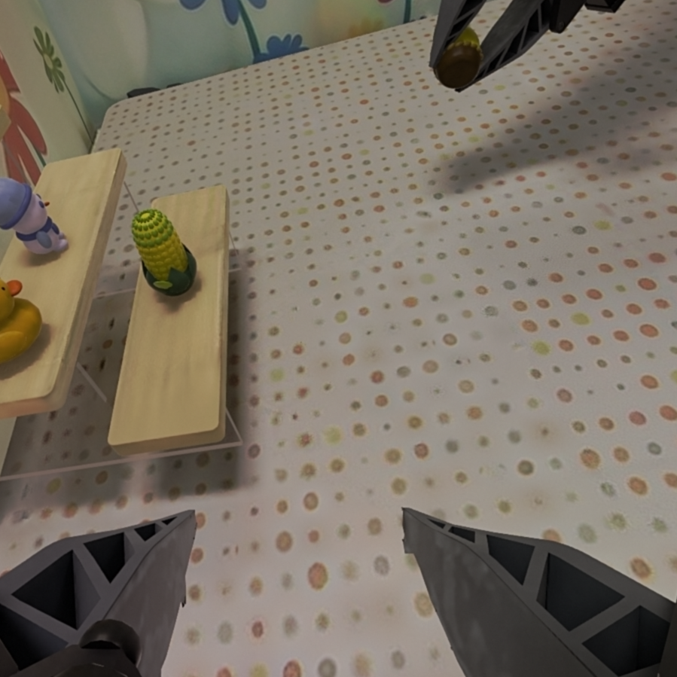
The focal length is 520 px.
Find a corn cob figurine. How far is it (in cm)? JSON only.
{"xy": [175, 271], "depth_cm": 27.9}
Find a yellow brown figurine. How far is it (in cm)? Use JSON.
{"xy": [464, 56], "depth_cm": 31.5}
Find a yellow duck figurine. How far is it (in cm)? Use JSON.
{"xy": [7, 322], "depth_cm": 21.6}
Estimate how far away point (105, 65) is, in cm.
65.8
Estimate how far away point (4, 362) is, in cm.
23.2
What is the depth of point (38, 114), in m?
0.501
